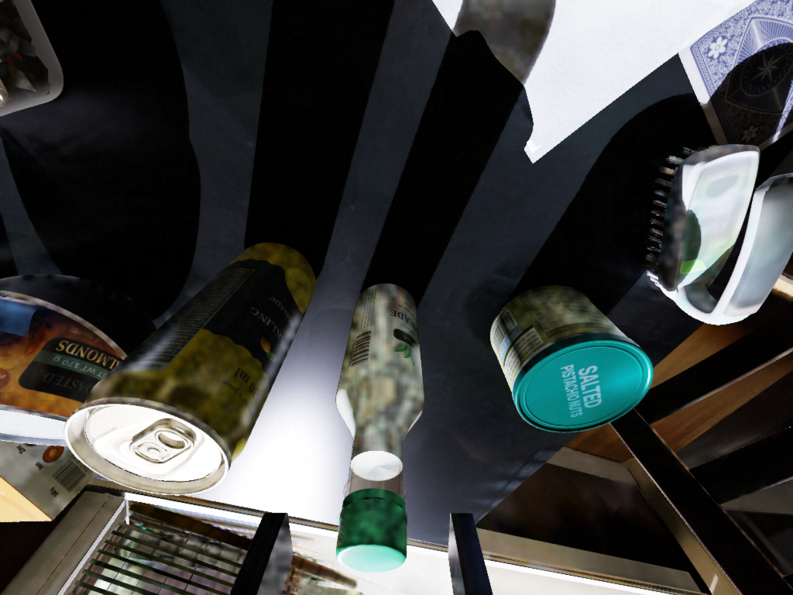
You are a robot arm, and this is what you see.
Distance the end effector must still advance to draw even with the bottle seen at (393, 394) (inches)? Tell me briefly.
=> 1.8 inches more.
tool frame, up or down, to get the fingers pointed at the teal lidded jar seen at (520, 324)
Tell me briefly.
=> You'd move up.
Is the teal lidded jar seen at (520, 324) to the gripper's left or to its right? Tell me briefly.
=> It's right for the teal lidded jar seen at (520, 324).
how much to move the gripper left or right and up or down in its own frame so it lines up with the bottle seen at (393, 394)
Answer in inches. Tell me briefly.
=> You'd move 0.3 inches right and 0.8 inches up.
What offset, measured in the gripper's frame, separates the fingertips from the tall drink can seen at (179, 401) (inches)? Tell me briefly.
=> It needs 2.5 inches left, 1.8 inches up and 0.2 inches forward.
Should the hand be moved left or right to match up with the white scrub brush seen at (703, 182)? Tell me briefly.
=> It's right for the white scrub brush.
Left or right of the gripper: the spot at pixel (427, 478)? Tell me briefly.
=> Easy: right.
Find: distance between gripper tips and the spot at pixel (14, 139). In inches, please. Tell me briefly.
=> My estimate: 11.6 inches.
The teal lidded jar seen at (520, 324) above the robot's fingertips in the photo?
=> Yes.
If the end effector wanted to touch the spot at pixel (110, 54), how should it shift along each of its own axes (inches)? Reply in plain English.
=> 5.7 inches left, 7.4 inches up and 4.4 inches forward in the hand's frame.
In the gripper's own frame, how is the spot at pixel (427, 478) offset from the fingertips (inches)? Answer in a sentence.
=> It's 1.8 inches right, 8.2 inches down and 8.4 inches forward in the gripper's frame.
